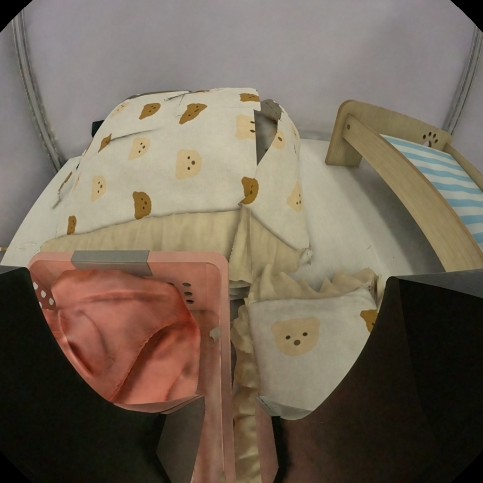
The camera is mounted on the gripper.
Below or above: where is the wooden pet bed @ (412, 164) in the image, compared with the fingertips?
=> The wooden pet bed @ (412, 164) appears above the fingertips in the image.
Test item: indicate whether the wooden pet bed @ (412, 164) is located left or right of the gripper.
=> Right for the wooden pet bed @ (412, 164).
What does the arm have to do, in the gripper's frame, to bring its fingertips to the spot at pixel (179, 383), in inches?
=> The gripper should go 1.5 in to the left, 1.3 in down and 1.5 in forward.
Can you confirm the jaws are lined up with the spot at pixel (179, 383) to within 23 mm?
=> no
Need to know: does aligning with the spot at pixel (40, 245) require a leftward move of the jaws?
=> yes
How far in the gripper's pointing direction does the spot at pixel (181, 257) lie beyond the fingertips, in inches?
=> 3.1 in in the pointing direction.
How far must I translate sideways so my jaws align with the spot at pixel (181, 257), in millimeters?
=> 40 mm to the left or so.
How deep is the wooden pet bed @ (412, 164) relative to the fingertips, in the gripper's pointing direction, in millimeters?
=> Still 145 mm.
